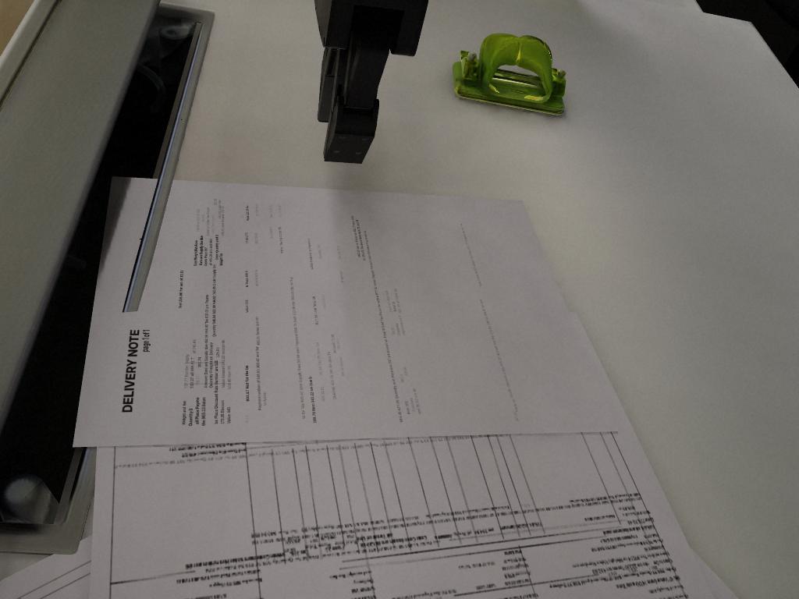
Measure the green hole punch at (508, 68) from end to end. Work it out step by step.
Physical size ≈ 9.5 cm
Edge pixels: (461, 60), (565, 79)
Size in the image = √((565 - 461)² + (79 - 60)²) = 106 px
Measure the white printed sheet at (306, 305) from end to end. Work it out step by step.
Physical size ≈ 29.6 cm
Edge pixels: (92, 311), (562, 298)
Size in the image = √((562 - 92)² + (311 - 298)²) = 470 px
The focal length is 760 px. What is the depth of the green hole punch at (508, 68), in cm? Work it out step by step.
Depth = focal length · physical size / size in the image = 760 · 9.5 / 106 = 68.1 cm
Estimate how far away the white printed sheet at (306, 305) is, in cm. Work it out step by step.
Depth = focal length · physical size / size in the image = 760 · 29.6 / 470 = 47.9 cm
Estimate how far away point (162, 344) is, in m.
0.42
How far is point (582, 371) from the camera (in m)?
0.47
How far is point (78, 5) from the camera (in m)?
0.62
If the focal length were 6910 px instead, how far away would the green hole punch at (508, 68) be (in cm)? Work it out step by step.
Depth = focal length · physical size / size in the image = 6910 · 9.5 / 106 = 619.3 cm
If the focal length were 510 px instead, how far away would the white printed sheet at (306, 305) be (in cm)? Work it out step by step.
Depth = focal length · physical size / size in the image = 510 · 29.6 / 470 = 32.1 cm
